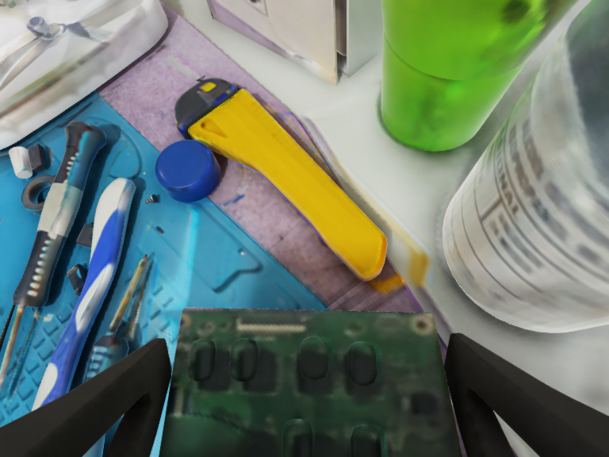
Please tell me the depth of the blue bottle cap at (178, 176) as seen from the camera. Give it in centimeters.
about 18.3 cm
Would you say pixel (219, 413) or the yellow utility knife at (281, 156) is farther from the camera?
the yellow utility knife at (281, 156)
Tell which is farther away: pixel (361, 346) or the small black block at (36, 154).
the small black block at (36, 154)
